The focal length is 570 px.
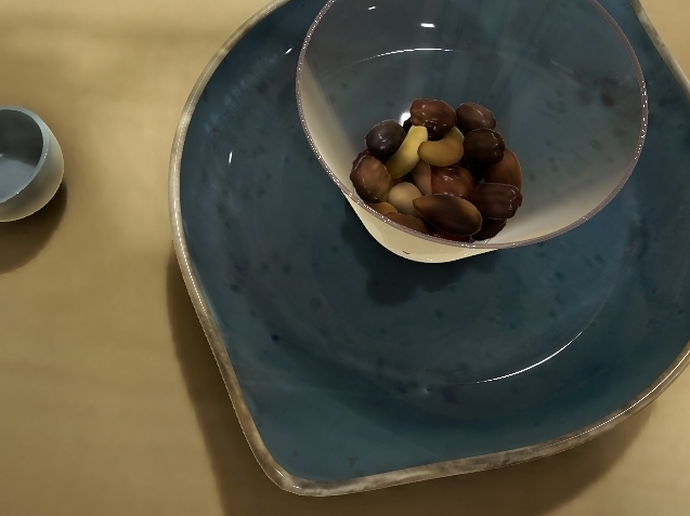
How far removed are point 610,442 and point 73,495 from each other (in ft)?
0.587

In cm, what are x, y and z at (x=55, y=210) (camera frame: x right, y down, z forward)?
(-11.0, -1.8, 21.6)

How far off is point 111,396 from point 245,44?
0.434 ft

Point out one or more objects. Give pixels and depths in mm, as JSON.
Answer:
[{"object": "reddish-brown dried fruit", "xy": [372, 171], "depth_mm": 188}, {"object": "raisin", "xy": [393, 135], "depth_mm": 193}, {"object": "almond", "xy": [452, 221], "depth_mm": 183}]

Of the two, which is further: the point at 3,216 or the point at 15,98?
the point at 15,98

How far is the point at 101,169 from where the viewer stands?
0.728 ft

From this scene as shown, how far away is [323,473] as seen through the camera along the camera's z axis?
5.69 inches

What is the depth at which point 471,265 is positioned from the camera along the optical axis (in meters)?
0.200

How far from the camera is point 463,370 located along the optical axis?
189 mm

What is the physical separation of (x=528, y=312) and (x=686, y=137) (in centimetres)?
8.3

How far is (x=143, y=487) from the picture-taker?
0.187 meters

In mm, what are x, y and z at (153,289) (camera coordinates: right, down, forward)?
(-70, 11, 208)

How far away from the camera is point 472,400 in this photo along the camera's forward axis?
0.183 metres

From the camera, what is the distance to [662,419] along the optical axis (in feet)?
0.648

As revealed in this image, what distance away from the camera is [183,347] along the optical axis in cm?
20.1

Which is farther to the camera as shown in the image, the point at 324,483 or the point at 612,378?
the point at 612,378

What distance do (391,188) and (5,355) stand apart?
0.146m

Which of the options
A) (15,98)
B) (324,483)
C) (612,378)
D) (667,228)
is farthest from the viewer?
(15,98)
